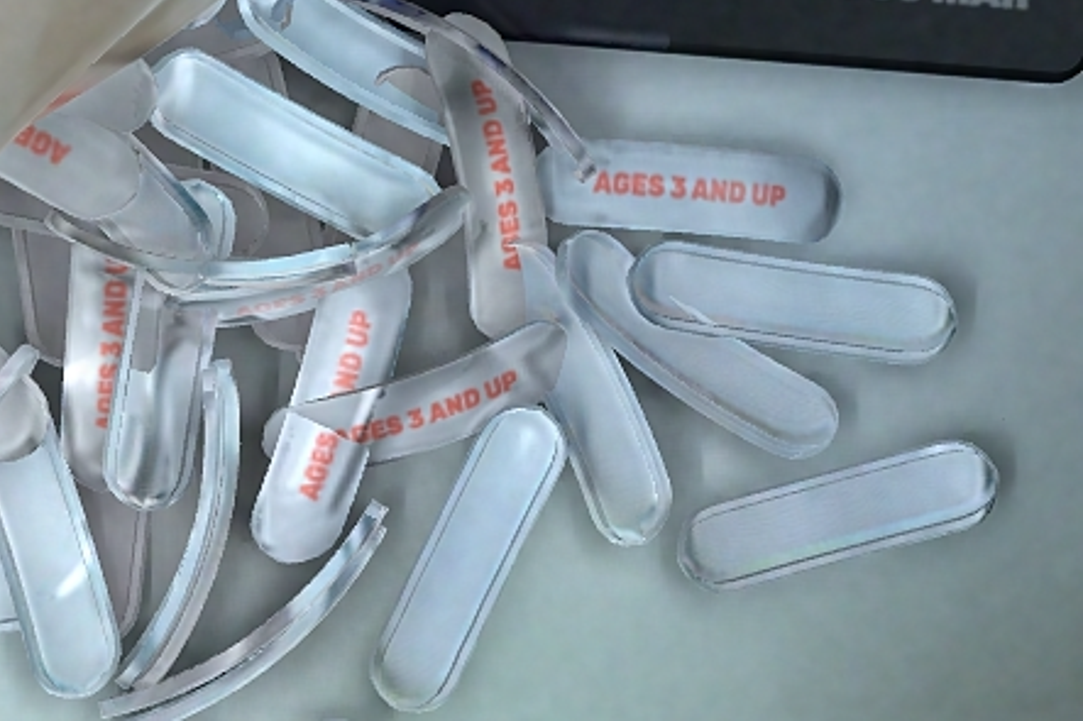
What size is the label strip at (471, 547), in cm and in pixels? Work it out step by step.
True size ~ 7.5 cm
Edge pixels: (394, 708), (540, 406)
Size in pixels = sqrt((540 - 394)**2 + (708 - 406)**2) = 335 px
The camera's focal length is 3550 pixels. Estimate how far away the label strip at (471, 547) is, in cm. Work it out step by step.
Depth = focal length * true size / size in pixels = 3550 * 7.5 / 335 = 79.5 cm
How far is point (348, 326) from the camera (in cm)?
79.2
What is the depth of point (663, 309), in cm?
80.5
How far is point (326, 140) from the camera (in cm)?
79.8
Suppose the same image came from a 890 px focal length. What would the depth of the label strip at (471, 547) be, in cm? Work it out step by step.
Depth = focal length * true size / size in pixels = 890 * 7.5 / 335 = 19.9 cm
